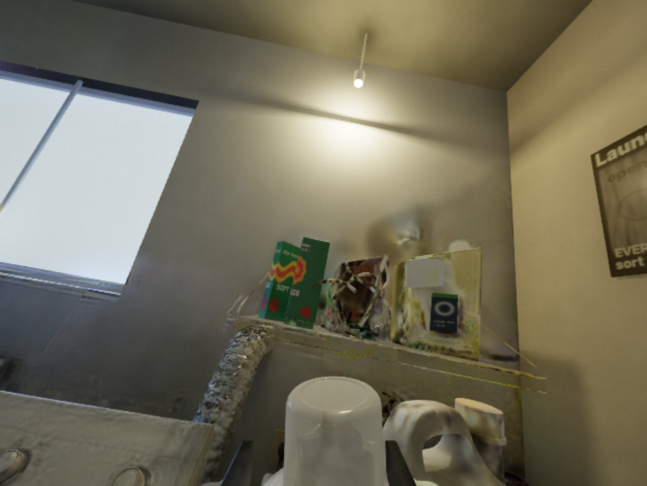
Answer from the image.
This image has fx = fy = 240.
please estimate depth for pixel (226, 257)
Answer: 839 millimeters
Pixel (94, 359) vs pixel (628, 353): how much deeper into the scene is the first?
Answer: 158 millimeters
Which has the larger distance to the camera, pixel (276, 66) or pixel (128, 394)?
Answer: pixel (276, 66)
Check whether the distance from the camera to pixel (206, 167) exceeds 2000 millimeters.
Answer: no
